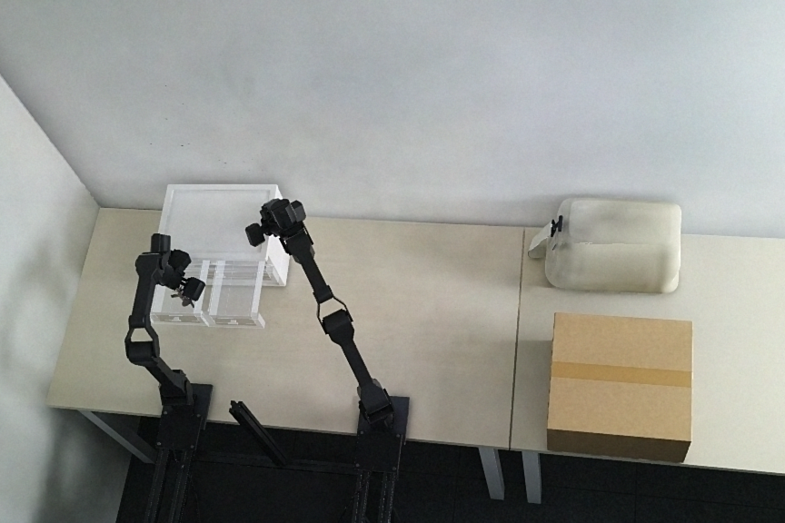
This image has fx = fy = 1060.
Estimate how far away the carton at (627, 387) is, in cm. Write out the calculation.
Real span ≈ 35.9 cm
Opposite edges: (549, 383), (692, 392)
Span in the image = √((692 − 549)² + (392 − 383)²) = 143 px
Depth = focal length × real span ÷ span in the image = 1060 × 35.9 ÷ 143 = 266.1 cm
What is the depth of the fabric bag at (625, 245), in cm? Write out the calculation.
Real span ≈ 41.7 cm
Opposite edges: (532, 240), (680, 248)
Span in the image = √((680 − 532)² + (248 − 240)²) = 148 px
Depth = focal length × real span ÷ span in the image = 1060 × 41.7 ÷ 148 = 298.7 cm
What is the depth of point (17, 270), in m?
3.05
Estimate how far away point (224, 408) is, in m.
3.15
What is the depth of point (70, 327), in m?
3.36
